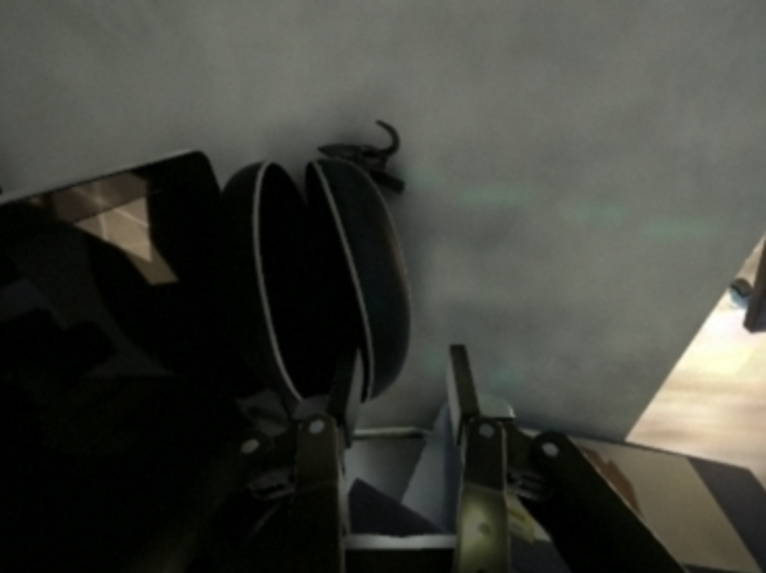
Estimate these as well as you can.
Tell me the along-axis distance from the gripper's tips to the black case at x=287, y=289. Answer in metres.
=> About 0.058 m
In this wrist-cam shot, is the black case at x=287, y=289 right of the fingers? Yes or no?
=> No
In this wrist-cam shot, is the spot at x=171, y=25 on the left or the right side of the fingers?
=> Left
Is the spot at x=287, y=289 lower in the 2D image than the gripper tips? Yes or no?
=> No
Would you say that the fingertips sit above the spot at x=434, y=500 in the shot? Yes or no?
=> Yes
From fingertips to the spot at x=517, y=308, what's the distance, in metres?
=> About 0.093 m
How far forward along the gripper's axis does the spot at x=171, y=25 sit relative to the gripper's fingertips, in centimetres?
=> About 7.4 cm
